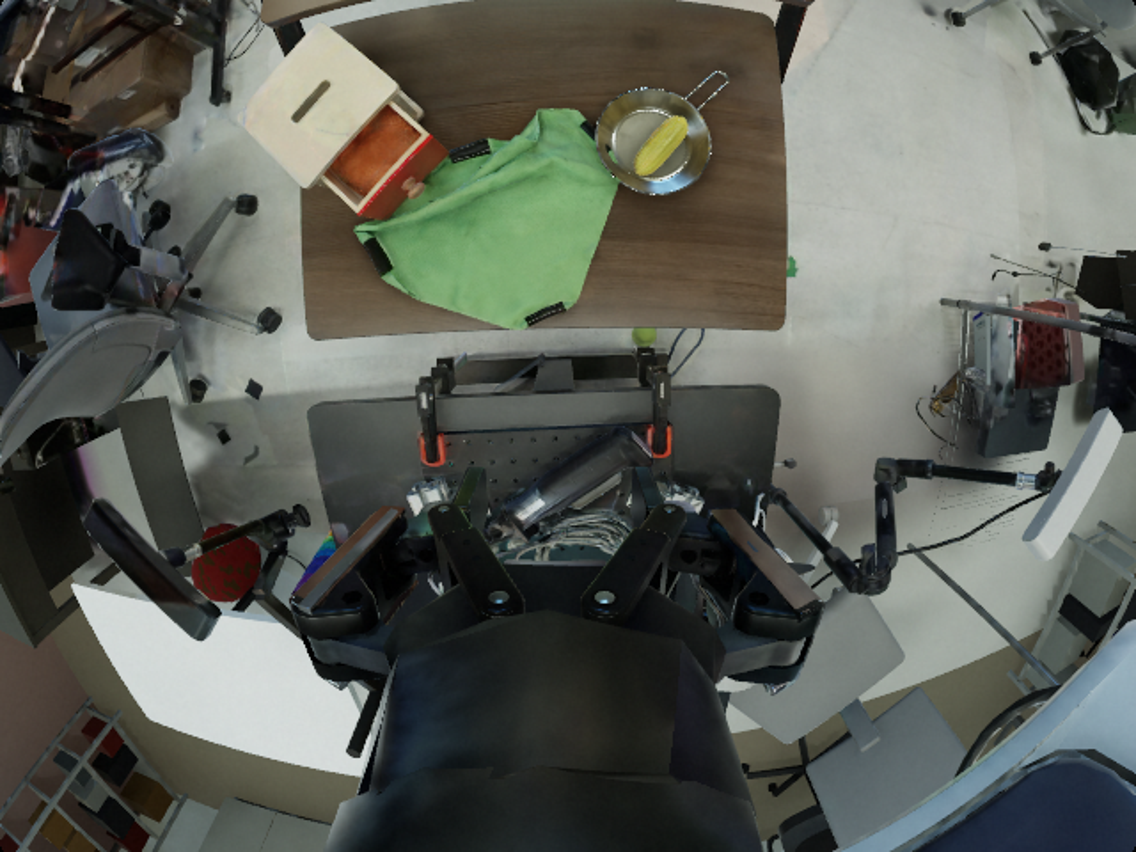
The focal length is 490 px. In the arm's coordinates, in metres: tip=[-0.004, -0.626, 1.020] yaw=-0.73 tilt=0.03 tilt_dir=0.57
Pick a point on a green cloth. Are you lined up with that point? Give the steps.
Green cloth: pixel (506, 235)
Going straight down, the gripper lands at: (563, 311)
Offset right in the image ≈ -0.066 m
Offset up in the image ≈ 0.141 m
Image right, in the arm's axes = (cos(yaw), sin(yaw)) = (cos(-0.73), sin(-0.73)) = (0.745, -0.667)
Image up, in the arm's axes = (-sin(yaw), cos(yaw)) = (0.667, 0.745)
Move = offset right * image right + offset up * image up = -0.066 * (0.745, -0.667) + 0.141 * (0.667, 0.745) = (0.045, 0.149) m
New position = tip + move = (-0.004, -0.626) + (0.045, 0.149) = (0.041, -0.477) m
Distance to move = sqrt(0.045^2 + 0.149^2) = 0.156 m
Lined up (within 0.02 m)? 0.156 >= 0.02, so no
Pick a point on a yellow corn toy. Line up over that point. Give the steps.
Yellow corn toy: pixel (648, 155)
Going straight down, the gripper lands at: (563, 311)
Offset right in the image ≈ 0.099 m
Offset up in the image ≈ 0.233 m
Image right, in the arm's axes = (cos(yaw), sin(yaw)) = (cos(-0.73), sin(-0.73)) = (0.745, -0.667)
Image up, in the arm's axes = (-sin(yaw), cos(yaw)) = (0.667, 0.745)
Move = offset right * image right + offset up * image up = 0.099 * (0.745, -0.667) + 0.233 * (0.667, 0.745) = (0.229, 0.108) m
New position = tip + move = (-0.004, -0.626) + (0.229, 0.108) = (0.225, -0.518) m
Distance to move = sqrt(0.229^2 + 0.108^2) = 0.253 m
Already lined up (within 0.02 m)? 0.253 >= 0.02, so no
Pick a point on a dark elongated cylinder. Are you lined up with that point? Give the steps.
Dark elongated cylinder: pixel (595, 460)
Going straight down, the gripper lands at: (563, 311)
Offset right in the image ≈ 0.035 m
Offset up in the image ≈ -0.107 m
Image right, in the arm's axes = (cos(yaw), sin(yaw)) = (cos(-0.73), sin(-0.73)) = (0.745, -0.667)
Image up, in the arm's axes = (-sin(yaw), cos(yaw)) = (0.667, 0.745)
Move = offset right * image right + offset up * image up = 0.035 * (0.745, -0.667) + (-0.107) * (0.667, 0.745) = (-0.045, -0.103) m
New position = tip + move = (-0.004, -0.626) + (-0.045, -0.103) = (-0.049, -0.729) m
Distance to move = sqrt((-0.045)^2 + (-0.103)^2) = 0.112 m
Lined up (within 0.02 m)? 0.112 >= 0.02, so no
